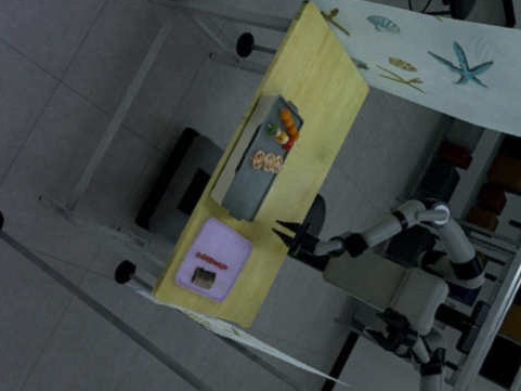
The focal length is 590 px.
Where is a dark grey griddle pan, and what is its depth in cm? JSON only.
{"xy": [256, 191], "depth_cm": 178.7}
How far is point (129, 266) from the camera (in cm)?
268.6
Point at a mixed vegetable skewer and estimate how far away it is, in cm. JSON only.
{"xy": [276, 134], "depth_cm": 173.0}
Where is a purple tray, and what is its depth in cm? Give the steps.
Pixel: (232, 247)
Endpoints: (197, 292), (232, 229)
Apparent size = sqrt((232 - 197)^2 + (292 - 229)^2) = 72 px
Physical size: about 22.4 cm
Depth = focal length * physical size / apparent size = 590 * 22.4 / 72 = 183.6 cm
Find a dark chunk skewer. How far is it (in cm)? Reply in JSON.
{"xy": [206, 278], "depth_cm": 182.4}
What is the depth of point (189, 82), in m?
2.595
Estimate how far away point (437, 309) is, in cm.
195.6
